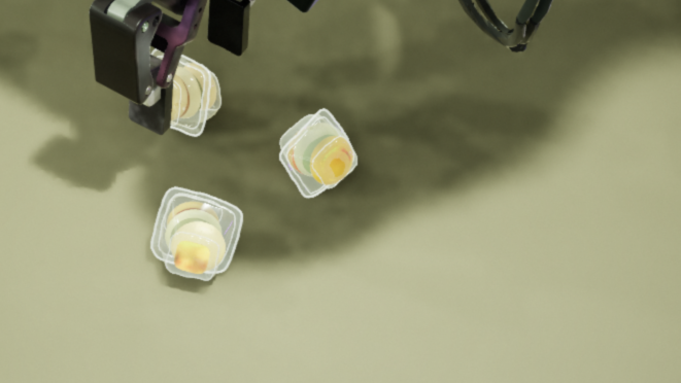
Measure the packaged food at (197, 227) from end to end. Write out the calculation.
Real size ~ 4.2 cm
Edges: (184, 276), (207, 193)
Apparent size = sqrt((207 - 184)**2 + (276 - 193)**2) = 86 px
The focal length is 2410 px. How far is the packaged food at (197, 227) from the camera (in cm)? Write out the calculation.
Distance = focal length * real size / apparent size = 2410 * 4.2 / 86 = 117.7 cm
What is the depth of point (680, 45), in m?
1.323
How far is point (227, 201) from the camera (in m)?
1.227
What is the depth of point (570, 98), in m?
1.291
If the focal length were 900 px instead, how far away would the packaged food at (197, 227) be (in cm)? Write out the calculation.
Distance = focal length * real size / apparent size = 900 * 4.2 / 86 = 44.0 cm
